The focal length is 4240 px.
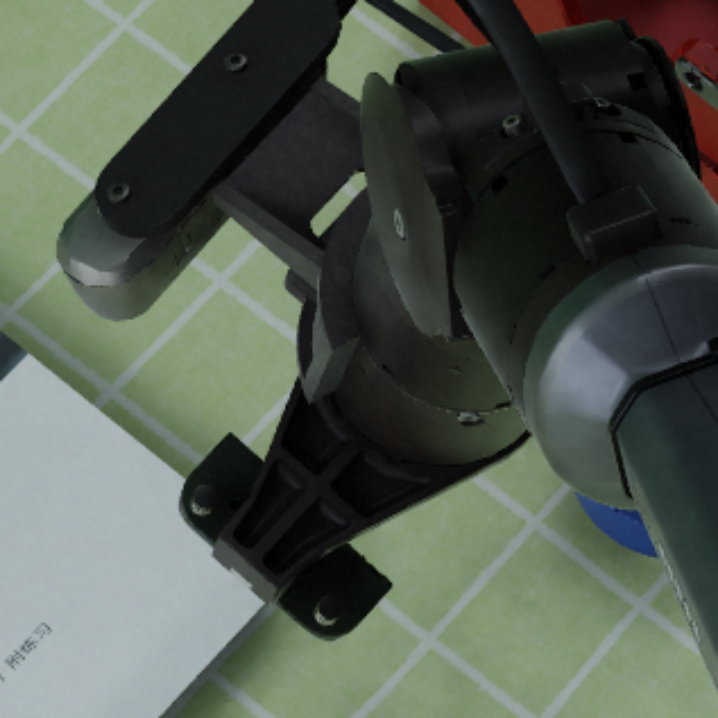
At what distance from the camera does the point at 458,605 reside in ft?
3.91

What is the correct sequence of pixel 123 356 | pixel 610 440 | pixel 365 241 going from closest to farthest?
pixel 610 440, pixel 365 241, pixel 123 356

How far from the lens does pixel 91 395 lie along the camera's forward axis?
1.22 metres

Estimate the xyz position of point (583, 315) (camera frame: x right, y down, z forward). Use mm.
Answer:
(44, -8, 825)

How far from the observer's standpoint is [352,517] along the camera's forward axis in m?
1.03

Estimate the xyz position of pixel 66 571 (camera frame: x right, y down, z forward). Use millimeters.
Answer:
(-81, 59, 1173)

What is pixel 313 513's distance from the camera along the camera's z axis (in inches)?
40.82

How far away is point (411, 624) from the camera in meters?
1.19

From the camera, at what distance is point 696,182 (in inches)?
34.30

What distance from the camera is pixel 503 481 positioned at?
1207 millimetres

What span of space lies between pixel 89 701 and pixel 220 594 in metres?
0.05

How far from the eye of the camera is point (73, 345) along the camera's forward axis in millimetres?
1225

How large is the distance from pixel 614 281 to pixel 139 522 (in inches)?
14.76

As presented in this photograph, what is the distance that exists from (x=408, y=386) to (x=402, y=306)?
0.139 feet

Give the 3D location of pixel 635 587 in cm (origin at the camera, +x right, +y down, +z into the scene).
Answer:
(7.8, 6.4, 119.3)

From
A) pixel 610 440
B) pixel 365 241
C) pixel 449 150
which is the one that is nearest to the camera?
pixel 610 440

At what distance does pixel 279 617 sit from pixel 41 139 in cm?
16.8

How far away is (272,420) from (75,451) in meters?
0.06

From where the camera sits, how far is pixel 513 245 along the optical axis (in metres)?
0.85

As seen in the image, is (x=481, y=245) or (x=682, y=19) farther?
(x=682, y=19)

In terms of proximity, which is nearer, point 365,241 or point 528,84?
point 528,84

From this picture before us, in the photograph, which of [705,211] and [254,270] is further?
[254,270]
